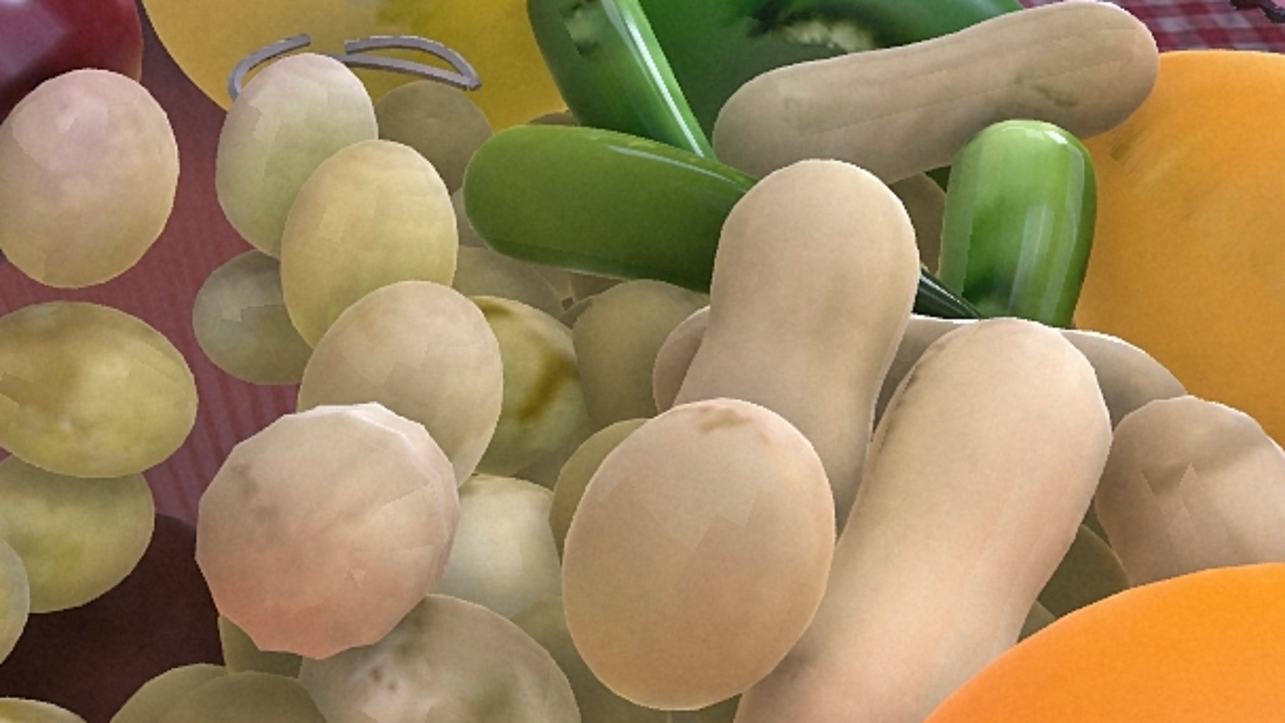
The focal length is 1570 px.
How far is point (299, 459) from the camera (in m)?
0.098
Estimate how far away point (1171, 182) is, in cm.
14.7
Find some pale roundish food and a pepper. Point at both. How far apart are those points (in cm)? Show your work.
Pale roundish food: pixel (299, 506), depth ≈ 9.6 cm
Pepper: pixel (588, 201), depth ≈ 14.8 cm
Difference across the image ≈ 2.4 cm
Depth difference = 14.8 − 9.6 = 5.2 cm
Straight-line distance = √(difference across the image² + depth difference²) = √(2.4² + 5.2²) = 5.7 cm
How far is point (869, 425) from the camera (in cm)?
11.7
